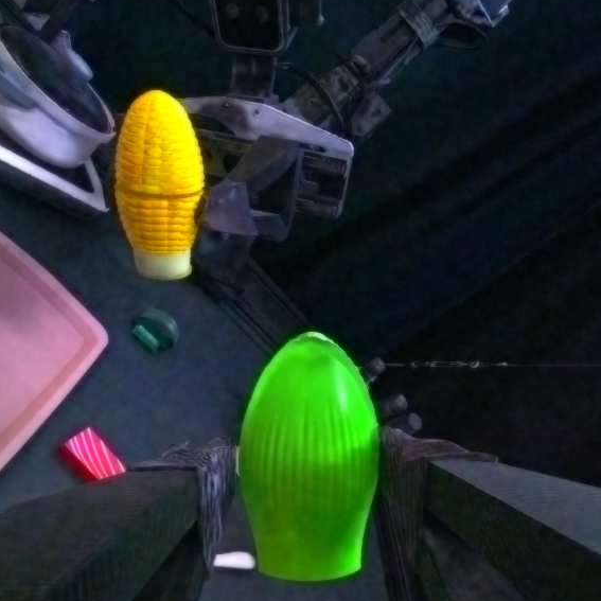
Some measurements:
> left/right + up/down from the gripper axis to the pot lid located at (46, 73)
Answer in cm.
left 21.2; up 14.1
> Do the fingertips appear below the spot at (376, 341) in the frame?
yes
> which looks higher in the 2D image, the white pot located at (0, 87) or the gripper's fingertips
the white pot located at (0, 87)
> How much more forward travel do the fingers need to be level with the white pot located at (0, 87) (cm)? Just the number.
34.3
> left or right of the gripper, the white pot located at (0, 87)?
left
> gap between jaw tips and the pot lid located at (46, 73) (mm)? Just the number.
449
